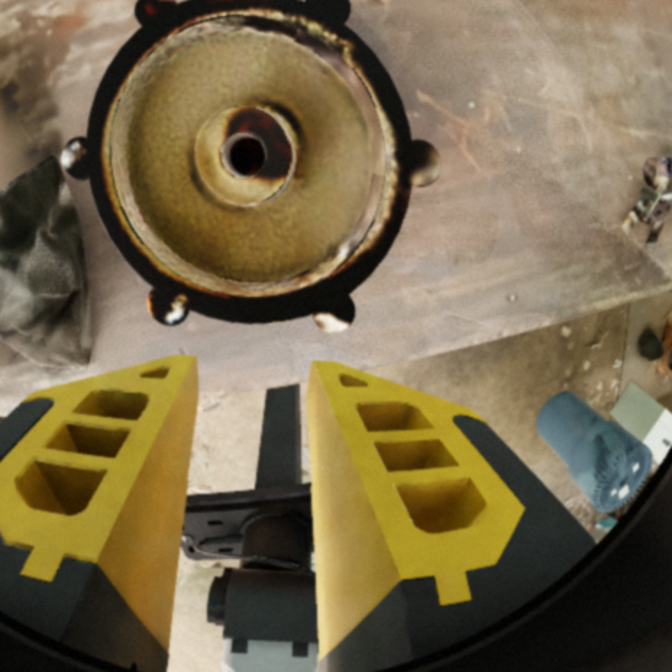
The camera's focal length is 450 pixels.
the round black-rimmed housing at (287, 157)-pixel (614, 407) closer to camera:
The round black-rimmed housing at (287, 157).
the dark grey rag at (18, 239) depth:
24.1 centimeters.
the round black-rimmed housing at (287, 157) distance from the blue cylinder at (593, 438):
140.0 centimeters.
pixel (210, 313) ↔ the dark grey rag at (18, 239) distance:
14.8 centimeters.
pixel (120, 620) or pixel (277, 154) nearer camera:
Pixel (120, 620).
